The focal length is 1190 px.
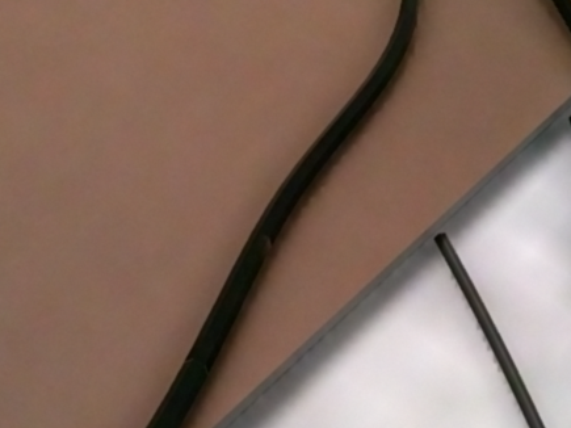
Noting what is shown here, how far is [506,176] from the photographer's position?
0.916 feet

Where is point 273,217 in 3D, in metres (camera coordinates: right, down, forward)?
(-0.002, 0.001, 0.237)

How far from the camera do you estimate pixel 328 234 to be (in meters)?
0.243

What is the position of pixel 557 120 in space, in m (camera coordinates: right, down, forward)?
(0.068, -0.023, 0.298)

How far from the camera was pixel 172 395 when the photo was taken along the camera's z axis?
0.661ft

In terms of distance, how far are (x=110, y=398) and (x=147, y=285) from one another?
27 mm

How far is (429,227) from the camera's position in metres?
0.256

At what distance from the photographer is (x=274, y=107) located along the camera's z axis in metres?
0.268

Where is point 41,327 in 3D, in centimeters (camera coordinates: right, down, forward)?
(-4.4, 2.0, 21.3)

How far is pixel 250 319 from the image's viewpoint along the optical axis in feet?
0.733

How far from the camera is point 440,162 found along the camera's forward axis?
26.6 centimetres

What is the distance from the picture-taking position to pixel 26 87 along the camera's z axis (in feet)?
0.843

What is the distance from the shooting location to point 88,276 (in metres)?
0.223
